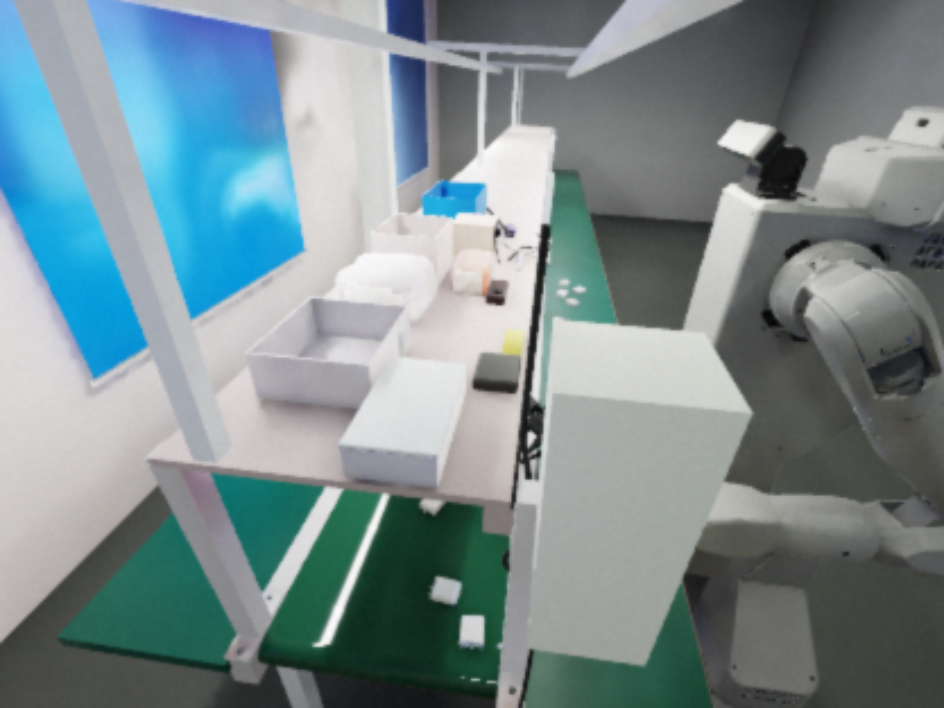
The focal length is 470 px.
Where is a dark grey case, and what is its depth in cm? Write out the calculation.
Pixel: (494, 376)
Opposite edges: (475, 370), (520, 375)
Size in the image = sqrt((520 - 475)^2 + (375 - 370)^2) = 45 px
True size ≈ 6.9 cm
Depth = focal length * true size / size in the image = 470 * 6.9 / 45 = 72.1 cm
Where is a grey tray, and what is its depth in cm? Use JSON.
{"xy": [322, 331], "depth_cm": 82.1}
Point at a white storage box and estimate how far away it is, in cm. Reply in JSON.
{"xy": [408, 473], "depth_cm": 52.8}
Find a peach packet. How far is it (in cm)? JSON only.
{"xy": [481, 268], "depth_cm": 98.9}
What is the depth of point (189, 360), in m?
0.489
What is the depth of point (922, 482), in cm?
70.2
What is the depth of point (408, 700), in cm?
138.5
